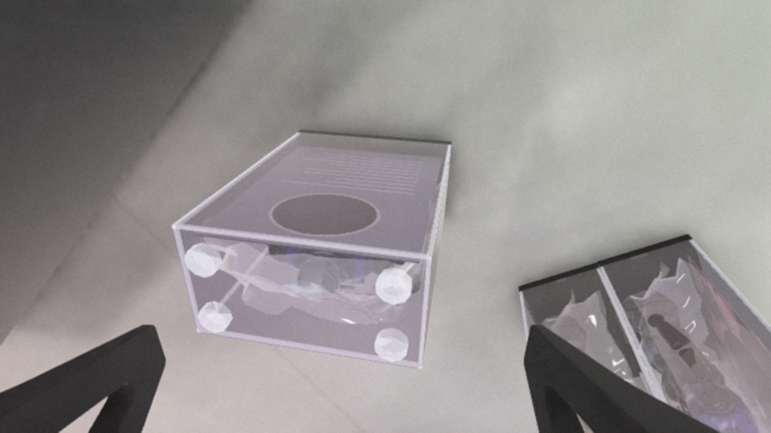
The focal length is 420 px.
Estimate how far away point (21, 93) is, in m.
0.108
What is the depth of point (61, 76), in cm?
11.5
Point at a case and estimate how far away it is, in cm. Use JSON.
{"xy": [293, 217], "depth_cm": 14.2}
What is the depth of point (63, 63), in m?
0.111
